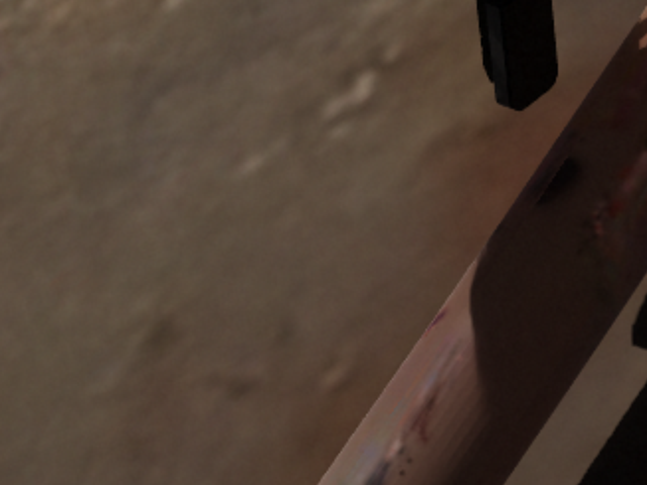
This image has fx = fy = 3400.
the rusty brown pipe near x=505, y=359 camera depth: 948 millimeters
true distance the rusty brown pipe near x=505, y=359 to pixel x=624, y=78: 92 millimeters
pixel x=501, y=416 depth from viewpoint: 947 millimeters
